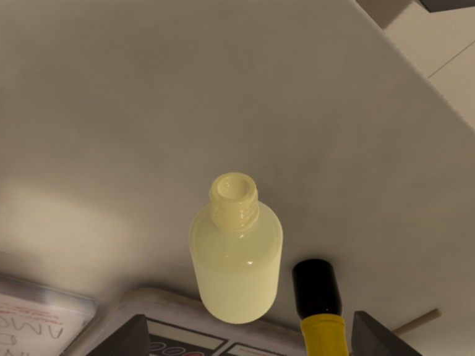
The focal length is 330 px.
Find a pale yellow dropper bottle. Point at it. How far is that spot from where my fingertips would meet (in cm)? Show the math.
Where the fingertips would meet: pixel (249, 328), depth ≈ 10.3 cm
Pale yellow dropper bottle: pixel (237, 284), depth ≈ 12.9 cm
Forward = object depth - fingertip depth = 12.9 - 10.3 = 2.6 cm
Right of the fingertips ≈ -0.4 cm
Down from the fingertips ≈ -0.5 cm
Distance = sqrt(forward^2 + right^2 + down^2) = sqrt(2.6^2 + (-0.4)^2 + (-0.5)^2) = 2.7 cm
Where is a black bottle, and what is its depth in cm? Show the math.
Pixel: (315, 304)
Edges: (312, 259), (321, 321)
Span in pixels = sqrt((321 - 312)^2 + (321 - 259)^2) = 63 px
Real span ≈ 3.4 cm
Depth = focal length * real span / span in pixels = 330 * 3.4 / 63 = 17.8 cm
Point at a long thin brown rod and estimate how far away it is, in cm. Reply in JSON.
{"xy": [428, 317], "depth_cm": 23.2}
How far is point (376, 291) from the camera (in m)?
0.216
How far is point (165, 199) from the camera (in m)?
0.154
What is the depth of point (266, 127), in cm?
12.6
